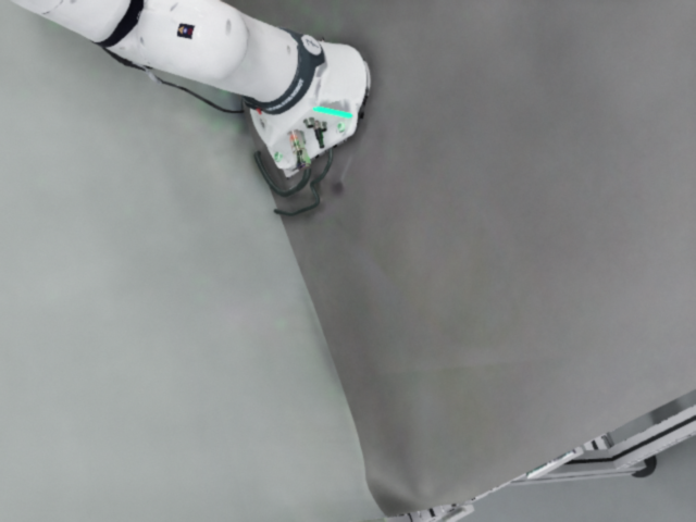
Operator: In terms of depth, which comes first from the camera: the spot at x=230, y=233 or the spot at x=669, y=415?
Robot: the spot at x=230, y=233
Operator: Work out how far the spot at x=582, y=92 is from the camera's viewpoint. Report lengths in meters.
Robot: 1.38 metres
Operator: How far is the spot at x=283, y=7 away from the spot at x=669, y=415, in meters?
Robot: 1.07 metres
